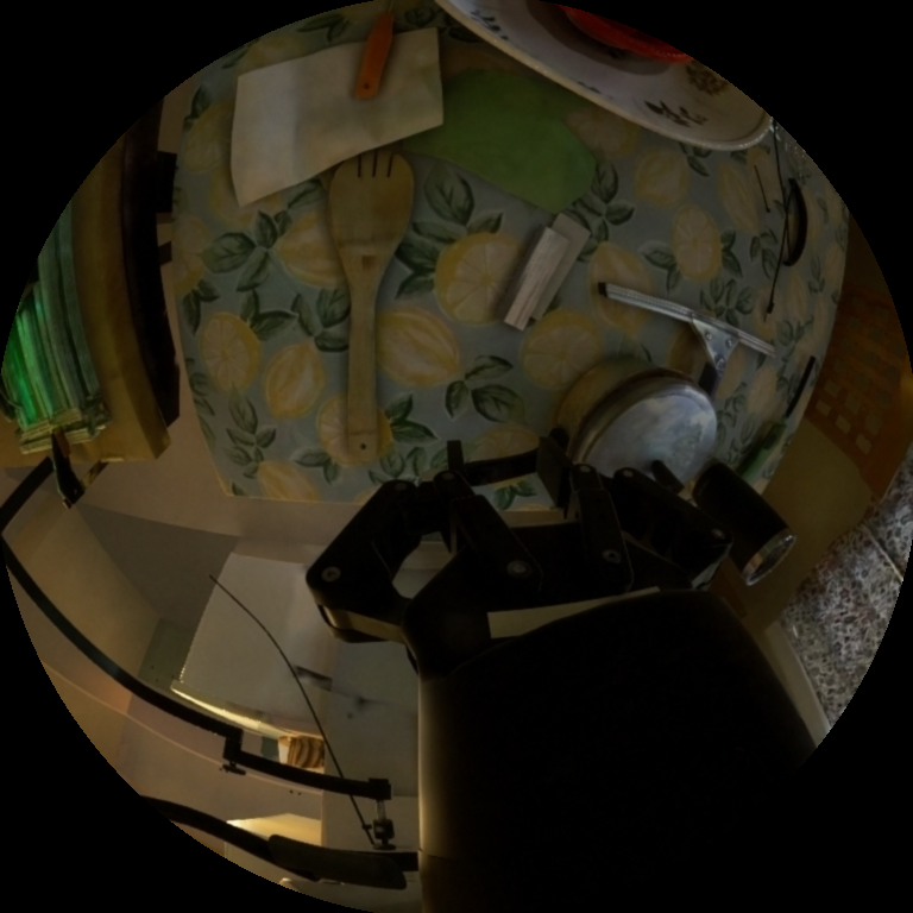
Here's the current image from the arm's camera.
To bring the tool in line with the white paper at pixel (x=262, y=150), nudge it left.
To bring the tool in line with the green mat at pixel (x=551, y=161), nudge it right.
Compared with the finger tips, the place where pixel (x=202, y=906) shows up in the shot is lower.
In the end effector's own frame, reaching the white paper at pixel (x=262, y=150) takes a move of 6.9 inches to the left, 9.3 inches up and 3.1 inches forward.
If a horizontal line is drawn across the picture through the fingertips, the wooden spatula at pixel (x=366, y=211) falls above it.
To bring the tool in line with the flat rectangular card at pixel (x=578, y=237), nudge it right.
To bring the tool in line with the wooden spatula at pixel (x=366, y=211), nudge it left.
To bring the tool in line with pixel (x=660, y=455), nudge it right.
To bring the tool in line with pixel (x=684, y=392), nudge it right.
